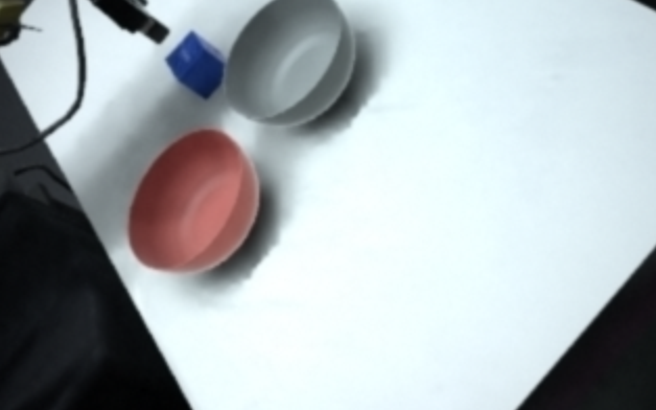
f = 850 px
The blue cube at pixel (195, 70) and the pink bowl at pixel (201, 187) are 0.157 m apart.
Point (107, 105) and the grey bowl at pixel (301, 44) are 0.373 m apart.
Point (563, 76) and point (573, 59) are 0.019 m apart.
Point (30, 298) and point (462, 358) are 0.593 m apart.
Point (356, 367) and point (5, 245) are 0.598 m apart.
